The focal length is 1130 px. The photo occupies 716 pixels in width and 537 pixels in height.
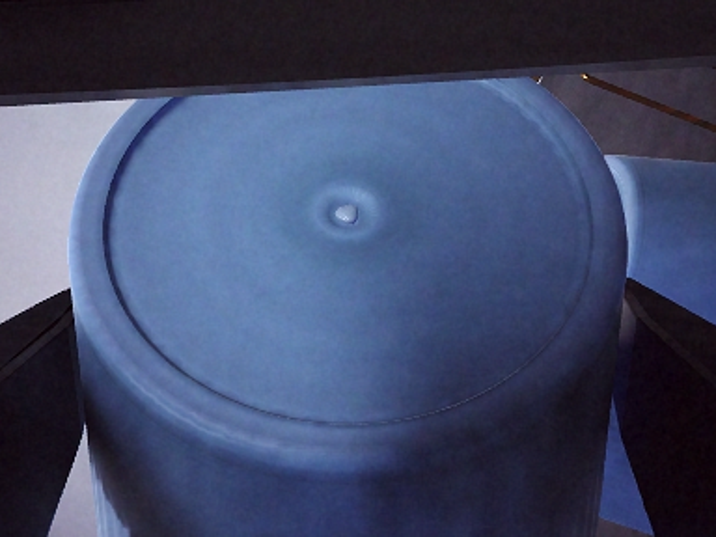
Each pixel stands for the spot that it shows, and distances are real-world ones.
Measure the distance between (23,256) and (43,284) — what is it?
0.117ft

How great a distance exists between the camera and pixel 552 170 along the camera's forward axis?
0.12 meters

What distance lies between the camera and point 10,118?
802mm

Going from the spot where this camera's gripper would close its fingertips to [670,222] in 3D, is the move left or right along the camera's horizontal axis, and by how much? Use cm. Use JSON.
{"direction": "right", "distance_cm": 8.9}

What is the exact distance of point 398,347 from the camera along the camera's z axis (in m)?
0.11

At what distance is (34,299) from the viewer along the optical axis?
0.95 meters

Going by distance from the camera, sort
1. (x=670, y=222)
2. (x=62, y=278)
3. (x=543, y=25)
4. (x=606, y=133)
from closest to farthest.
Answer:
(x=543, y=25) → (x=670, y=222) → (x=606, y=133) → (x=62, y=278)

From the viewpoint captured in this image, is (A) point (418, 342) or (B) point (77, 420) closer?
(A) point (418, 342)

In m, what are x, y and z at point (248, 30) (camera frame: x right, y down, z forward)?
(-0.002, -0.005, 0.021)

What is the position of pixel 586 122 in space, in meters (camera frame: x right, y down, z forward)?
(0.143, -0.091, 0.704)

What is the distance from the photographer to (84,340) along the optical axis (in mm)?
111

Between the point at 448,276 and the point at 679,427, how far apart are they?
31 mm

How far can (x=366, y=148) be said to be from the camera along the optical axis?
0.12m

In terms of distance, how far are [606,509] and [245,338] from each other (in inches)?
12.20

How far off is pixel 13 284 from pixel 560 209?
0.87 meters

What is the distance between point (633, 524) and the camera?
398 mm

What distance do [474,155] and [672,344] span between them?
2.9 centimetres

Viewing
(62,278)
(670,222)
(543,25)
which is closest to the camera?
(543,25)

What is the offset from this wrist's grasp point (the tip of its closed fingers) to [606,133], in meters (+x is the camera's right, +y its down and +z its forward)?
(0.150, -0.089, 0.527)

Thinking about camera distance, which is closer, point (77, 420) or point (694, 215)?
point (77, 420)

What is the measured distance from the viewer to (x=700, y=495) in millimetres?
115

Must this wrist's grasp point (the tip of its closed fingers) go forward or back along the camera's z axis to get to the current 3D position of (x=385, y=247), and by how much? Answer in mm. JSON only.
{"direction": "back", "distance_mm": 34}

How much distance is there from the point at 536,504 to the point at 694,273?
0.21 meters

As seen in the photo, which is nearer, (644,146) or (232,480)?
(232,480)

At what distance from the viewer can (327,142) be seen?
0.398 feet

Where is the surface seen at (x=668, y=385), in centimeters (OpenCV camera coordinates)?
(3.3, 1.3, 12.1)

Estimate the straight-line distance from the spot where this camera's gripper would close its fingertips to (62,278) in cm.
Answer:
81.9
